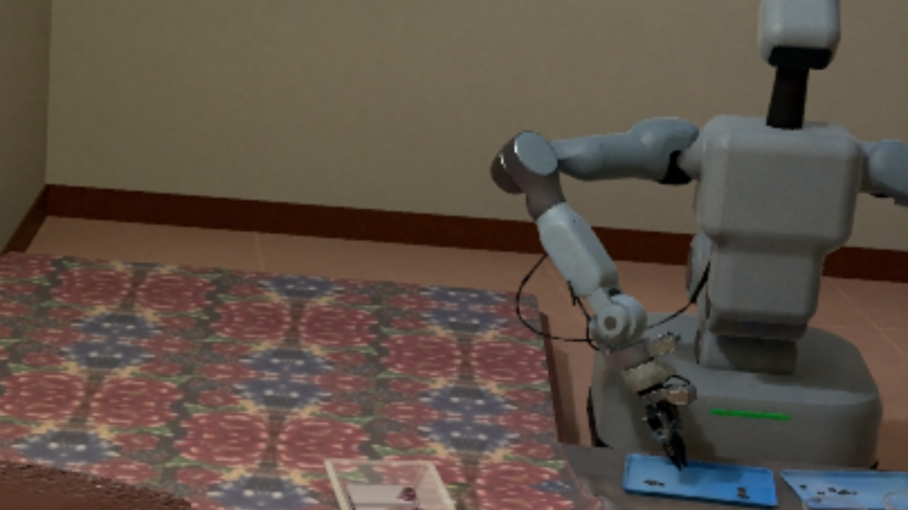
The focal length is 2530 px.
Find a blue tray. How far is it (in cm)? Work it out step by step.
Position in the image: (684, 481)
Edge pixels: (624, 473), (775, 490)
Span in the image = √((775 − 624)² + (490 − 473)²) = 152 px
Physical span ≈ 28.5 cm
Distance = focal length × physical span / span in the image = 2530 × 28.5 / 152 = 474.4 cm
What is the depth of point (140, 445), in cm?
478.4
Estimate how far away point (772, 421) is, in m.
5.10
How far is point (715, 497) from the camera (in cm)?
473.4
